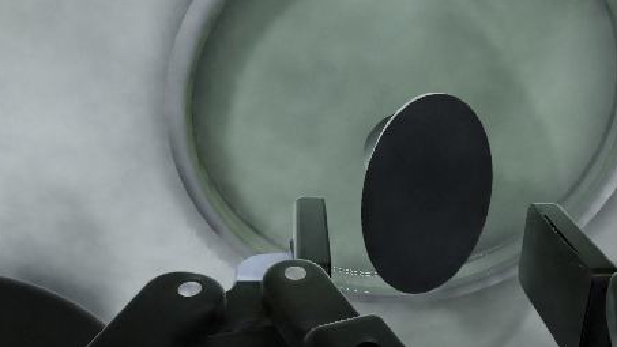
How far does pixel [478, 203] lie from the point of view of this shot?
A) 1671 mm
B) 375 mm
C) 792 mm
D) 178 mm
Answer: D
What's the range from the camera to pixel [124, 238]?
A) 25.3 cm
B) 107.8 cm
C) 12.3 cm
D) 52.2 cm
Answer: A
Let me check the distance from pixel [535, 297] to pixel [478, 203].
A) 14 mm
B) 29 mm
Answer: B
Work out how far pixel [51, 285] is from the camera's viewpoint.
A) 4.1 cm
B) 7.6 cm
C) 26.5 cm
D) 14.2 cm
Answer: C
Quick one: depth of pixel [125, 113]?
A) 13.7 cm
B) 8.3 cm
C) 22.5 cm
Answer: C
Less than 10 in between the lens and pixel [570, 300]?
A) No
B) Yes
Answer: B
